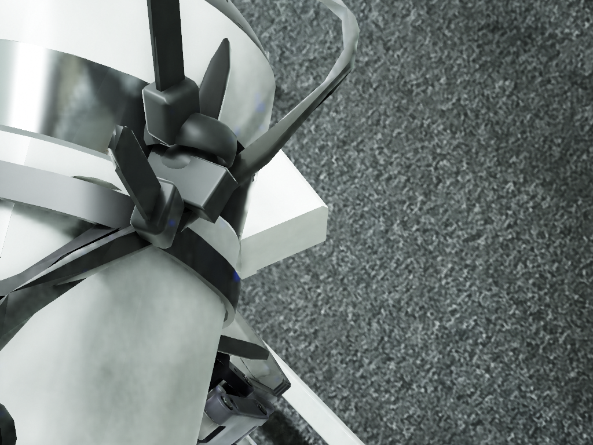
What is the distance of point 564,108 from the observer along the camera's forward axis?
120.1 centimetres

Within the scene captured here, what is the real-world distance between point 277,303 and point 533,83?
1.478 feet

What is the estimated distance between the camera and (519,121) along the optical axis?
4.014 ft

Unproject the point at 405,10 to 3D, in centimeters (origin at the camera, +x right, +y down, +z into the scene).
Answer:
(15.3, -29.7, 133.3)

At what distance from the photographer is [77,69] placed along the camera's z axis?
0.20 metres

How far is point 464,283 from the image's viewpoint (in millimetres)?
1206

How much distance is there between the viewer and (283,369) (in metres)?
1.05

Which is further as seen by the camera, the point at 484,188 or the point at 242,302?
the point at 242,302

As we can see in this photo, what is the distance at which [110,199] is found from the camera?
7.28 inches

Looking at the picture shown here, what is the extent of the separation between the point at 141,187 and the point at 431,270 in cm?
108.3

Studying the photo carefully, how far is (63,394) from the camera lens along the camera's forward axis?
0.590 ft

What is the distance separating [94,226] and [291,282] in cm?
113.2

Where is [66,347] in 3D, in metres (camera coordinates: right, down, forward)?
(-0.044, 0.024, 0.182)

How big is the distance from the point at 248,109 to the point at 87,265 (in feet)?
0.22

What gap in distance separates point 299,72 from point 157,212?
1.23 meters

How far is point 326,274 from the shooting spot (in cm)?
129.2

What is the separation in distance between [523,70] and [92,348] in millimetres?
1126

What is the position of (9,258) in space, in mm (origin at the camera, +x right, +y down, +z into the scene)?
(-55, 7, 182)

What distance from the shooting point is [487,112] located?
1.25 metres

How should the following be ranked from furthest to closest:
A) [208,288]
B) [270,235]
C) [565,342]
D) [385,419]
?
1. [385,419]
2. [565,342]
3. [270,235]
4. [208,288]

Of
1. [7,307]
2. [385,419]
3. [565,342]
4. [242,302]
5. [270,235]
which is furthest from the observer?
[242,302]

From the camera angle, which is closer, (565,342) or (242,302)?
(565,342)

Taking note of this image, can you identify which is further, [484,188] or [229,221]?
[484,188]
